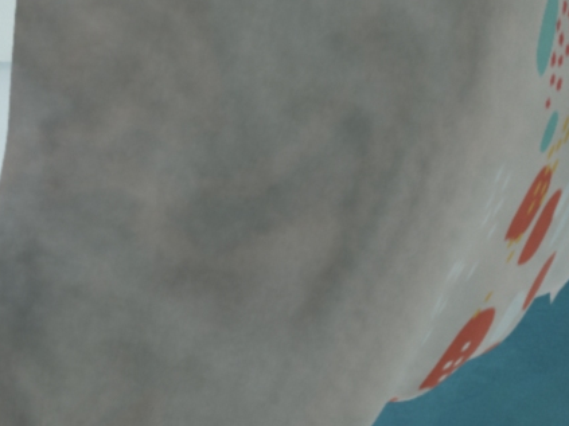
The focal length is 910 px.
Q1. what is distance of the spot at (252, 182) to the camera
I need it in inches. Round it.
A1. 8

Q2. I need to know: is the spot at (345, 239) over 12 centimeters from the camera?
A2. Yes

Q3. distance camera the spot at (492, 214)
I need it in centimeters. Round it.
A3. 28

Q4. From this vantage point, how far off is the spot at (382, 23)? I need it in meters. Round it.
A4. 0.18

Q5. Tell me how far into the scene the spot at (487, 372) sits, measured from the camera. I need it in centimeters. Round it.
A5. 132

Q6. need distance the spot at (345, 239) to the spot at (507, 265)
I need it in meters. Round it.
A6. 0.16

